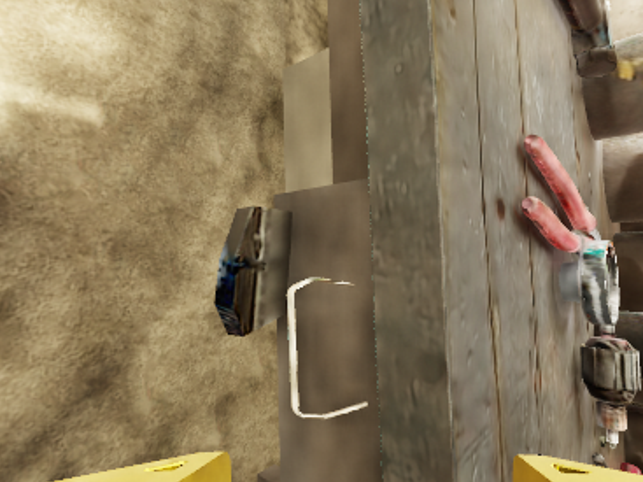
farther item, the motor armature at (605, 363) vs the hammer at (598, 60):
hammer
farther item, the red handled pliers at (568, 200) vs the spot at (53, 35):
spot at (53, 35)
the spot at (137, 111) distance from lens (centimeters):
81.4
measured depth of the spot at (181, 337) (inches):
33.8
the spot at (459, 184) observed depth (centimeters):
15.4
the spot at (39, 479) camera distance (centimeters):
70.8
